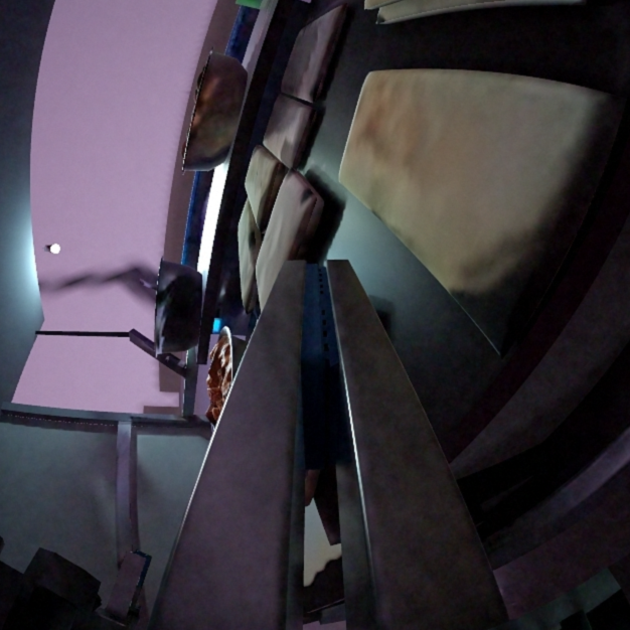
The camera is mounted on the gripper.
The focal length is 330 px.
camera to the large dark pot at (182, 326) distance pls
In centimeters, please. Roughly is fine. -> Roughly 66 cm.
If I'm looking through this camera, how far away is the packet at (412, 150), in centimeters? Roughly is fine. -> It's about 14 cm away.
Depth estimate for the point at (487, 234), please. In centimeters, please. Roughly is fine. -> About 10 cm from the camera.
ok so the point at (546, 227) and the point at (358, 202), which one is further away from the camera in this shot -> The point at (358, 202) is the more distant one.
